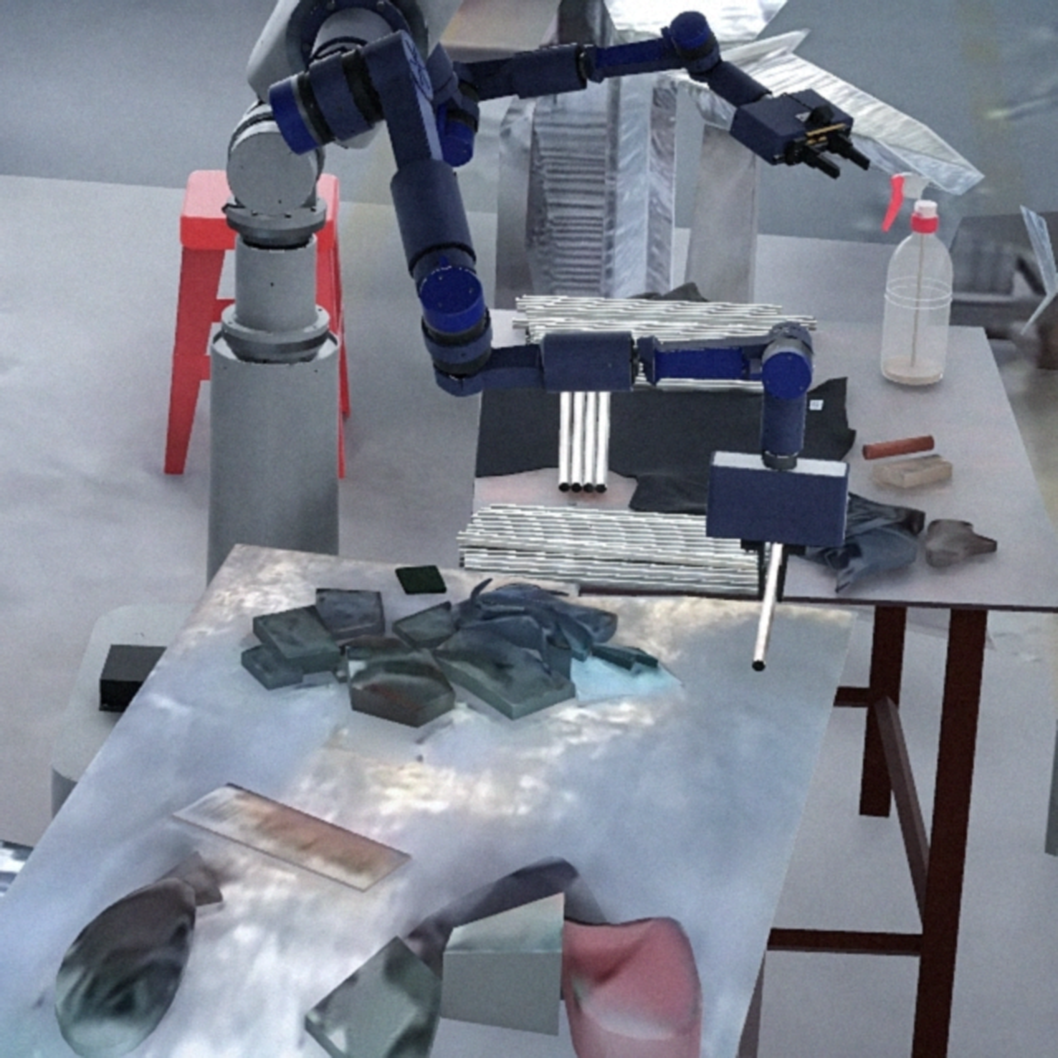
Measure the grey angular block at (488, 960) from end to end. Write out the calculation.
Real span ≈ 11.2 cm
Edges: (443, 959), (561, 964)
Span in pixels = √((561 - 443)² + (964 - 959)²) = 118 px
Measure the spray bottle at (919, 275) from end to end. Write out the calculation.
Real span ≈ 24.7 cm
Edges: (912, 384), (925, 200)
Span in pixels = √((925 - 912)² + (384 - 200)²) = 184 px
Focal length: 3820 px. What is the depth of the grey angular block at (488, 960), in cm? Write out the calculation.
Distance from the camera = focal length × real span / span in pixels = 3820 × 11.2 / 118 = 362.6 cm
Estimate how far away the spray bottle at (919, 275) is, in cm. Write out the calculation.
Distance from the camera = focal length × real span / span in pixels = 3820 × 24.7 / 184 = 512.8 cm
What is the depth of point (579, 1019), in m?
3.46
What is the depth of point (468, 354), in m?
4.00
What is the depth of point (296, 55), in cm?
443.6
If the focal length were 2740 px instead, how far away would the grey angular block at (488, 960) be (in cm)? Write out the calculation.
Distance from the camera = focal length × real span / span in pixels = 2740 × 11.2 / 118 = 260.1 cm
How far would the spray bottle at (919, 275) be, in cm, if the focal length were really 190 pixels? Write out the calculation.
Distance from the camera = focal length × real span / span in pixels = 190 × 24.7 / 184 = 25.5 cm
